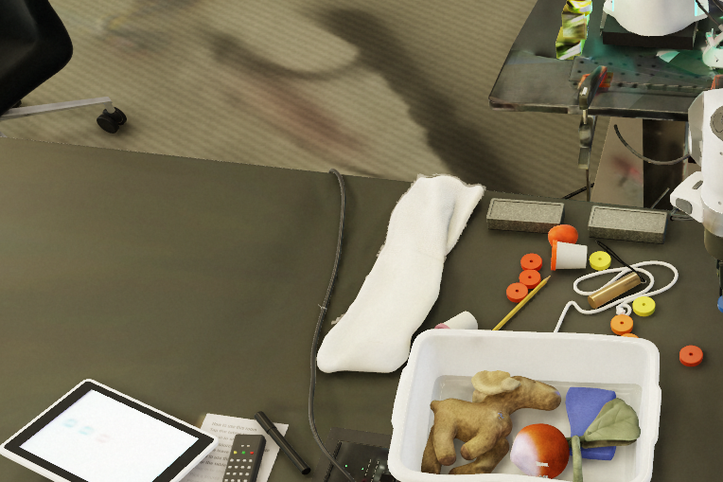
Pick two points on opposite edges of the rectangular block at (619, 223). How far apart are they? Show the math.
Physical span ≈ 12.9 cm
Edges: (588, 221), (666, 228)
Span in pixels = √((666 − 588)² + (228 − 221)²) = 78 px
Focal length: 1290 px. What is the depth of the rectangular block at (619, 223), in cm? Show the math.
Distance = focal length × physical span ÷ span in pixels = 1290 × 12.9 ÷ 78 = 213.3 cm
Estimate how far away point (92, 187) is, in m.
2.356
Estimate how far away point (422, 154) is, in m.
3.409
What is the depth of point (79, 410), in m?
1.940
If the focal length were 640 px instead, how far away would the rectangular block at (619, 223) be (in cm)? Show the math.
Distance = focal length × physical span ÷ span in pixels = 640 × 12.9 ÷ 78 = 105.8 cm
